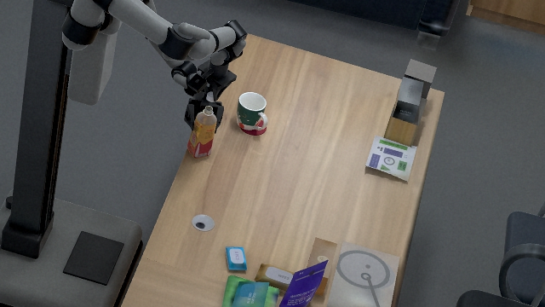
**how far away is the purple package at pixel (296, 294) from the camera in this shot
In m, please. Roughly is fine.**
4.1

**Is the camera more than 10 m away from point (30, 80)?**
Nope.

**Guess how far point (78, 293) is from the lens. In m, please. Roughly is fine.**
4.8

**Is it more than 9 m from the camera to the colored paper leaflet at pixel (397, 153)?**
Nope.

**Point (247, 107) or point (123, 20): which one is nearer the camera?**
point (123, 20)

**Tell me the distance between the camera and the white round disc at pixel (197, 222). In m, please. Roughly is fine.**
4.4

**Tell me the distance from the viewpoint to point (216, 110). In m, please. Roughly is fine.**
4.6

